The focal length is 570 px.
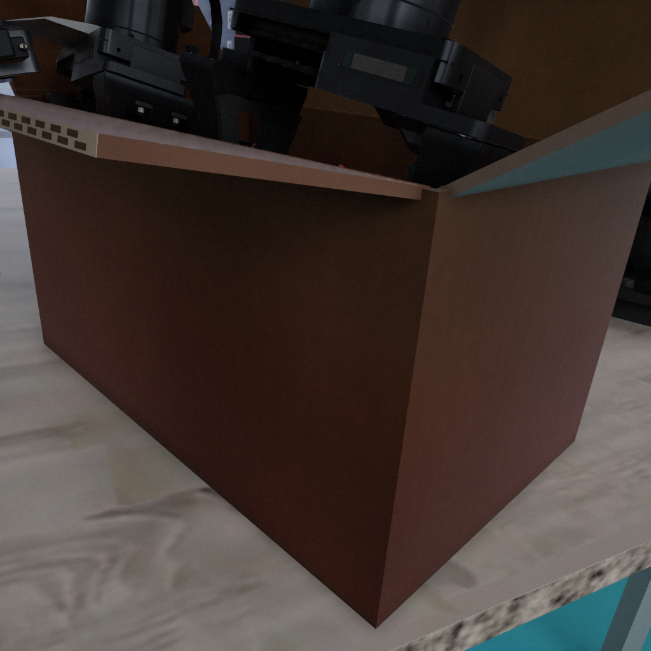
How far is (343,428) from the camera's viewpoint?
0.232m

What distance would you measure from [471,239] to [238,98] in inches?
4.94

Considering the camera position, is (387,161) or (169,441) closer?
(169,441)

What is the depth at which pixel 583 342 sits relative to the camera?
0.331 meters

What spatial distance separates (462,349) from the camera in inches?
8.66

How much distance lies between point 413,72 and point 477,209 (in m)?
0.050

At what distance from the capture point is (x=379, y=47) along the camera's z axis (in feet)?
0.642

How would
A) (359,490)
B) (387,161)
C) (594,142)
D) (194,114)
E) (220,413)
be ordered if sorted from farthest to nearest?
1. (387,161)
2. (194,114)
3. (220,413)
4. (359,490)
5. (594,142)

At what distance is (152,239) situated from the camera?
0.302m

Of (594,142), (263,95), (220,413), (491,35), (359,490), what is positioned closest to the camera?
(594,142)

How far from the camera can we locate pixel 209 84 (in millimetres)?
242

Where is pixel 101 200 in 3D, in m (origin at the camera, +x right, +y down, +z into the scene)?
(-0.130, -0.072, 0.332)

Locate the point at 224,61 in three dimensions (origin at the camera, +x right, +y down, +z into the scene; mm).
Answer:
(-46, -120, 260)

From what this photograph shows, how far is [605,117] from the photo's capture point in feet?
0.464

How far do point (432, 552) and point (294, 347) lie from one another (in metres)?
0.119

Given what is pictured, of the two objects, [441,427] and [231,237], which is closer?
[441,427]

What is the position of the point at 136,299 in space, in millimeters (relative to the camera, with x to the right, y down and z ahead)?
(-110, -15, 333)

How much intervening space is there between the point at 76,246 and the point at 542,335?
29.0 centimetres

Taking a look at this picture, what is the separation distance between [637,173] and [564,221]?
0.084 m

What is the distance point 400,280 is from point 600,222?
0.148 meters

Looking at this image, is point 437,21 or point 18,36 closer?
point 437,21

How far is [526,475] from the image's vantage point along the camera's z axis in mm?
337

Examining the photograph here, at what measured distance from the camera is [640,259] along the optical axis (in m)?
0.591
